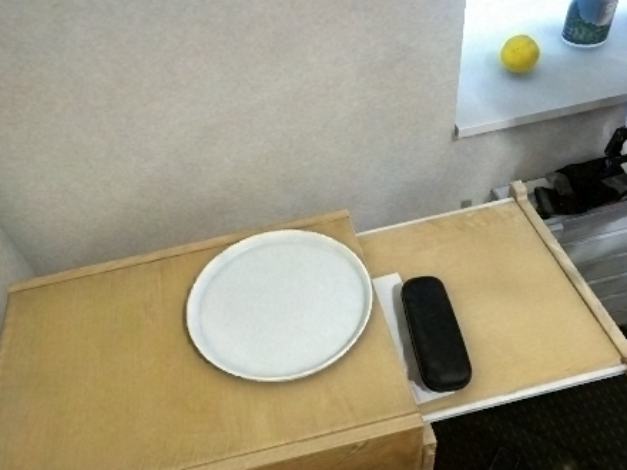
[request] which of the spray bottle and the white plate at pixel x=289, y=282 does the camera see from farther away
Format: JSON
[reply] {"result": "spray bottle"}
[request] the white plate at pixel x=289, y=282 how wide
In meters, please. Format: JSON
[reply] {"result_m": 0.265}
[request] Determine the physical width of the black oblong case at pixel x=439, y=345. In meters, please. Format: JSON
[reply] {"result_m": 0.065}
